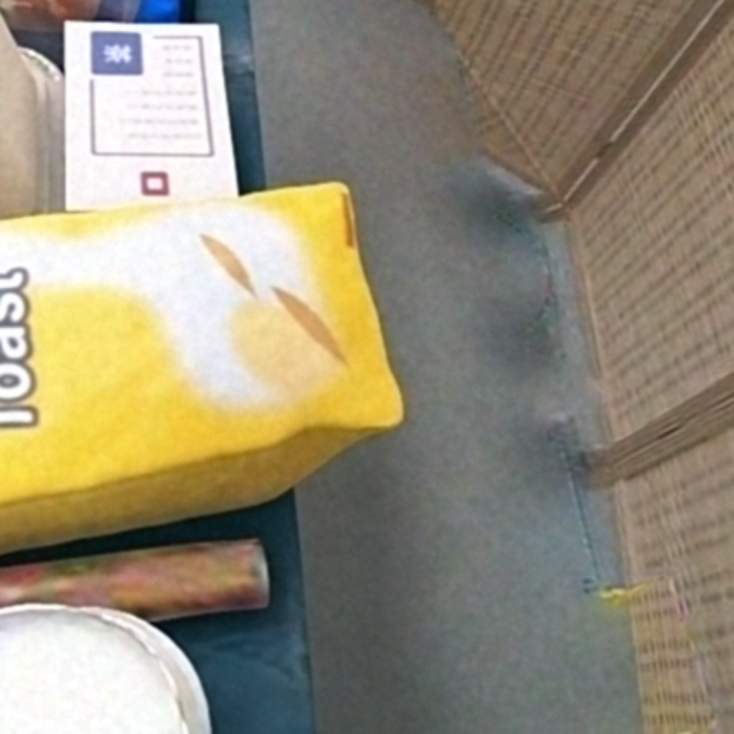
The range from the camera to the yellow snack box seen at (174, 422) is 22.3 cm.
The distance separating the yellow snack box seen at (174, 422) and pixel (91, 386) is roughly 2.9 cm.
The camera sees pixel (68, 649) at a depth of 12.9 cm.
The nearer to the camera, of pixel (169, 120) and pixel (52, 441), is pixel (52, 441).
Given pixel (73, 127) and pixel (77, 587), the farther one from the lens is pixel (73, 127).
Pixel (91, 386) lies at roughly 22.1 cm from the camera.
The vector from pixel (347, 405) to pixel (77, 587) has a length of 11.0 cm.
